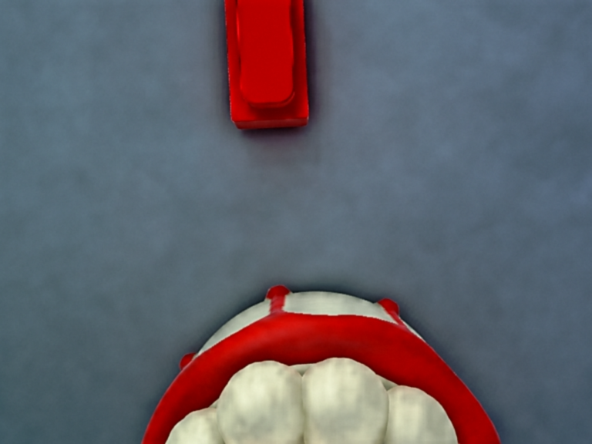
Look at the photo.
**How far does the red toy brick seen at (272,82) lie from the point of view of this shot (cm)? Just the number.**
9.8

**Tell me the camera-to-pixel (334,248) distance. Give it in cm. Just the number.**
11.2

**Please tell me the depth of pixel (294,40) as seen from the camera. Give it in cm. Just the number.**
10.1

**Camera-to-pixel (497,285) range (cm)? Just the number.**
11.2

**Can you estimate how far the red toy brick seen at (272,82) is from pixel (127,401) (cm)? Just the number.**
7.8

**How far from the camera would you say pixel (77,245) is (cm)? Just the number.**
11.3

